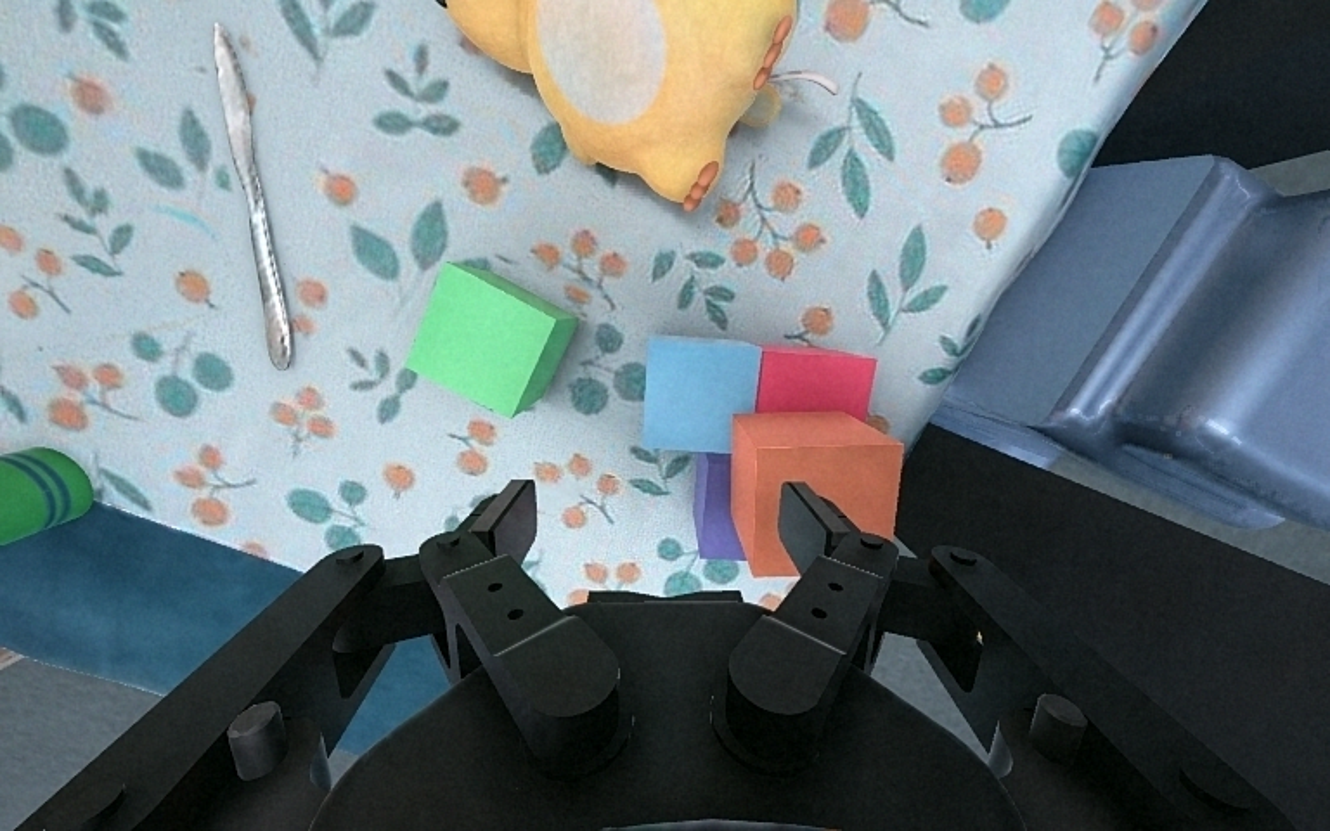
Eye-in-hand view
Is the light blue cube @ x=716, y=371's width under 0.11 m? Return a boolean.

True

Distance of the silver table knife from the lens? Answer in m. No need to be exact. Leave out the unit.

0.28

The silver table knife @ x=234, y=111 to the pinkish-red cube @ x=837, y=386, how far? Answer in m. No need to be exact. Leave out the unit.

0.44

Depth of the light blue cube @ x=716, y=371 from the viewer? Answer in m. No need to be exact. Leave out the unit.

0.25

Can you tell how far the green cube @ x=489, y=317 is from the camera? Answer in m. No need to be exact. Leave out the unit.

0.25

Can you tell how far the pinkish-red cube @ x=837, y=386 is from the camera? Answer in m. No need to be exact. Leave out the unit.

0.26

